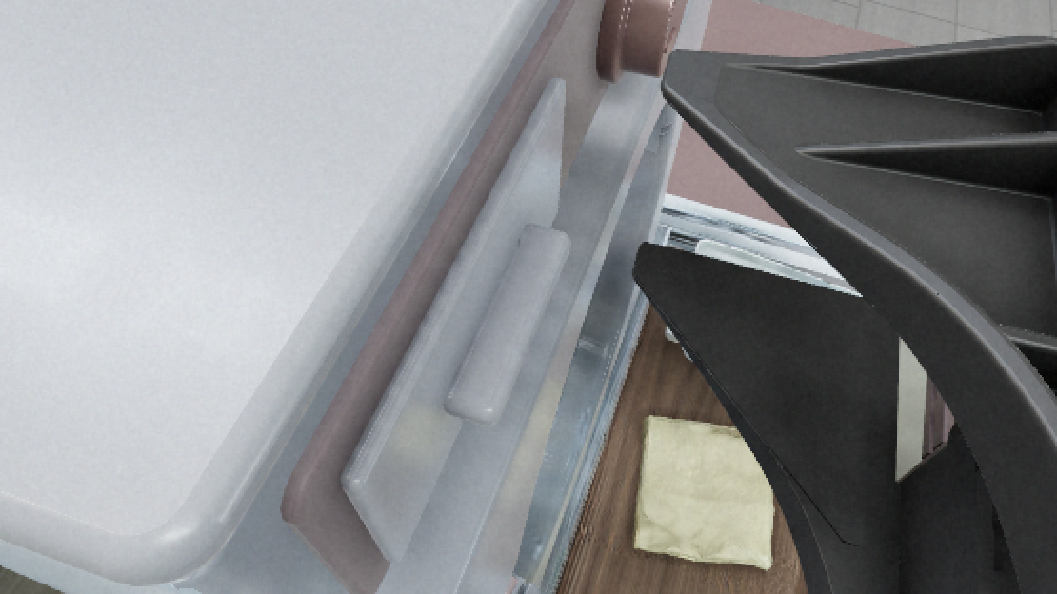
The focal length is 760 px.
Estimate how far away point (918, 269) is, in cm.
11.8
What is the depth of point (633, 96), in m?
0.272
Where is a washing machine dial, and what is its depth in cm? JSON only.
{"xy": [635, 16], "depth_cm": 21.5}
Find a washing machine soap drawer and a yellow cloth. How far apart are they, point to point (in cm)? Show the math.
Washing machine soap drawer: at (478, 336), depth ≈ 15.9 cm
Yellow cloth: at (684, 469), depth ≈ 58.1 cm
Difference in the image plane ≈ 17.2 cm
Depth difference = 58.1 − 15.9 = 42.2 cm
Distance = √(difference in the image plane² + depth difference²) = √(17.2² + 42.2²) = 45.6 cm
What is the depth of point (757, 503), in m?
0.565
